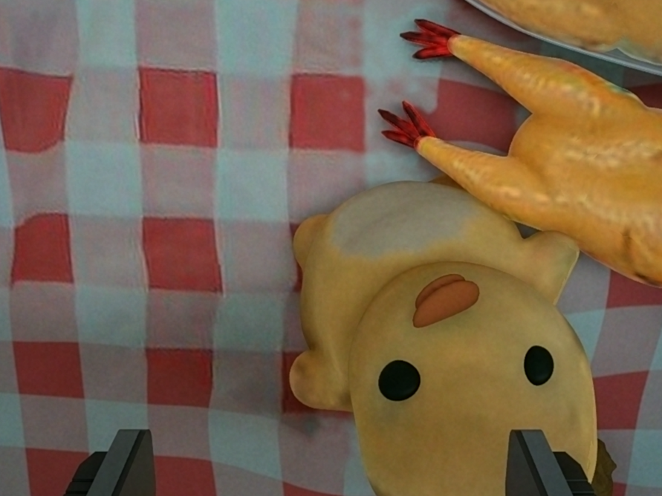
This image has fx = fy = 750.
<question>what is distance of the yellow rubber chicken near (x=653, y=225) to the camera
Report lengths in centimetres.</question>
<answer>around 31 cm</answer>
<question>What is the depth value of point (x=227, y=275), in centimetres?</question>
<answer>around 43 cm</answer>
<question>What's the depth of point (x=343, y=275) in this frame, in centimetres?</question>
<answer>around 33 cm</answer>
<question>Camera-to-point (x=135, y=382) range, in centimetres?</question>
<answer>around 46 cm</answer>
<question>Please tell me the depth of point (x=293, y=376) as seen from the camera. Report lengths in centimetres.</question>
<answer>around 37 cm</answer>
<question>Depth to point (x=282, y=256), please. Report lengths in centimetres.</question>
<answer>around 43 cm</answer>
